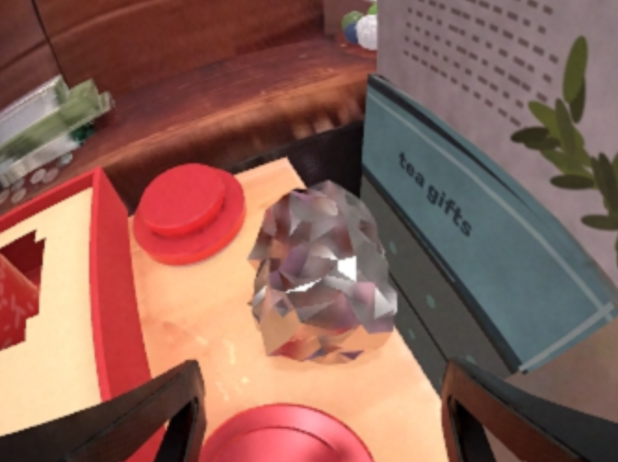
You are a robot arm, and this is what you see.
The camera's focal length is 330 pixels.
Could you tell me whether the crumpled silver foil near (297, 269) would fit into a gap 4 in wide?
[A] Yes
[B] No
A
Distance of the teal carton near (487, 238) from the lens?
[A] 6 in
[B] 2 in
[C] 3 in
[D] 10 in
D
Which of the crumpled silver foil near (297, 269) or the red lid near (167, 216) is the shorter distance from the camera?
[A] the crumpled silver foil
[B] the red lid
A
